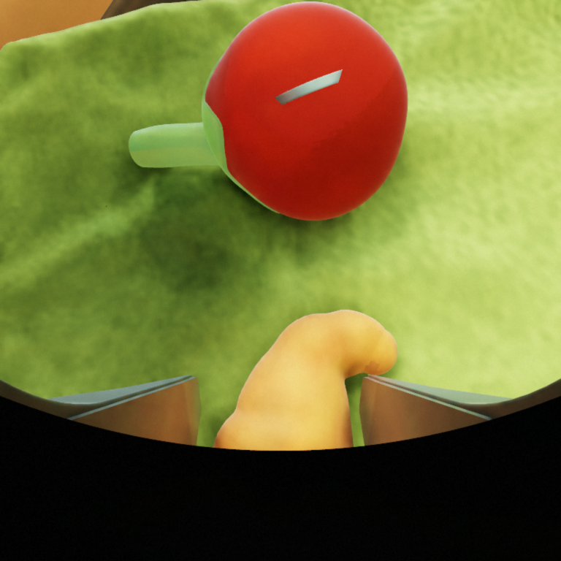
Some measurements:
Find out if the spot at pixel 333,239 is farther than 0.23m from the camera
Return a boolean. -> False
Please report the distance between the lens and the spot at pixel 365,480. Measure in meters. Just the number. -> 0.018
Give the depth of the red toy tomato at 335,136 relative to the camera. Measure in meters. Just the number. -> 0.117
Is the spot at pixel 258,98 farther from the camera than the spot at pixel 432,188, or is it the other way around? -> spot at pixel 432,188
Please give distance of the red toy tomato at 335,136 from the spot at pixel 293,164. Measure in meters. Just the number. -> 0.011
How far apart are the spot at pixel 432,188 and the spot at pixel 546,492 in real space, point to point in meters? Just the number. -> 0.149
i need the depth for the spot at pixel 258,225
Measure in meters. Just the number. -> 0.157
